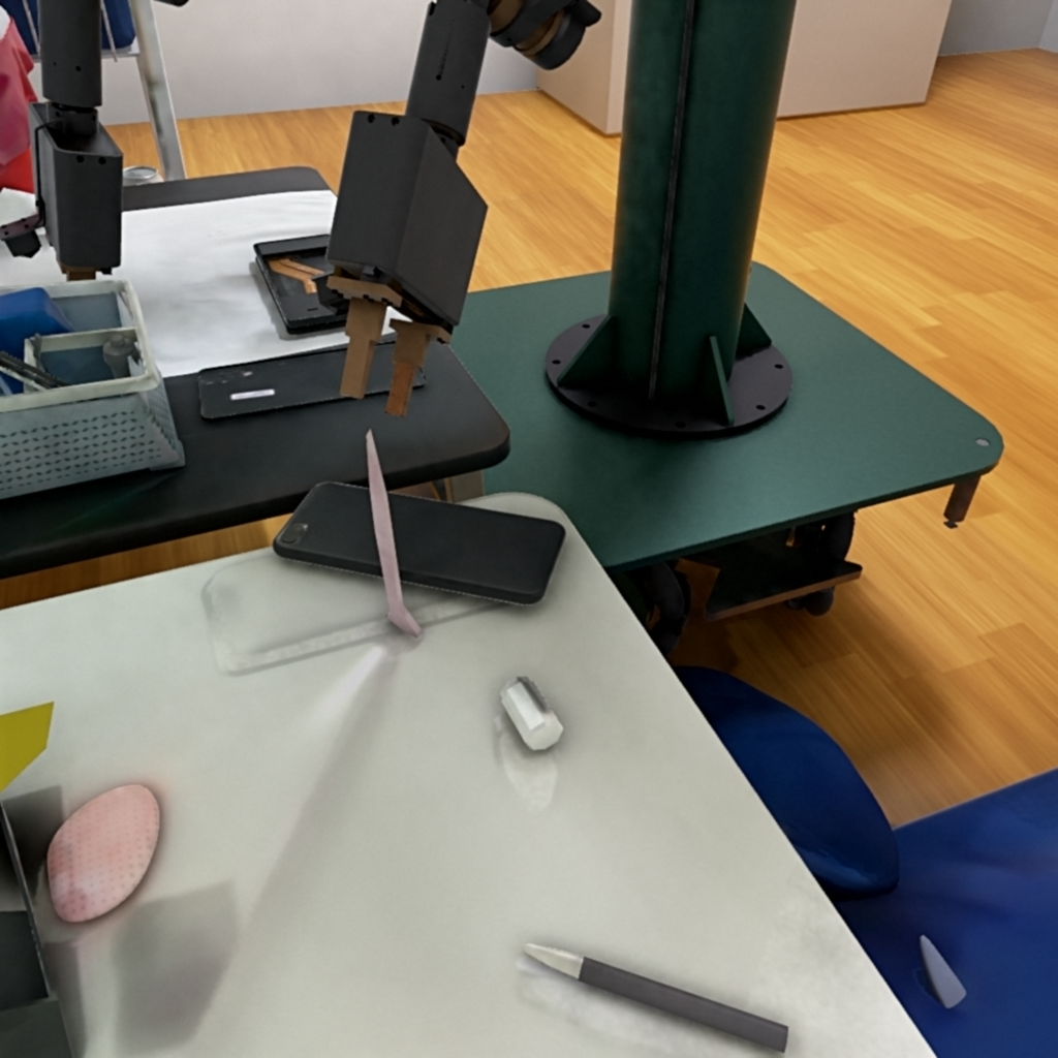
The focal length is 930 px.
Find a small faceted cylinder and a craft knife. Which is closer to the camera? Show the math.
Small faceted cylinder: at (539, 717), depth ≈ 45.8 cm
Craft knife: at (595, 972), depth ≈ 37.5 cm
Compare the depths: 37.5 < 45.8
Closer: craft knife
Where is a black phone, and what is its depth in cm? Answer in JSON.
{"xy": [524, 553], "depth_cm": 56.6}
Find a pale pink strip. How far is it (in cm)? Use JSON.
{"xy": [380, 504], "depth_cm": 47.7}
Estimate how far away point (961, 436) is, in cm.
87.2
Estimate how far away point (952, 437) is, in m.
0.871
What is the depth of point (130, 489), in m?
0.645
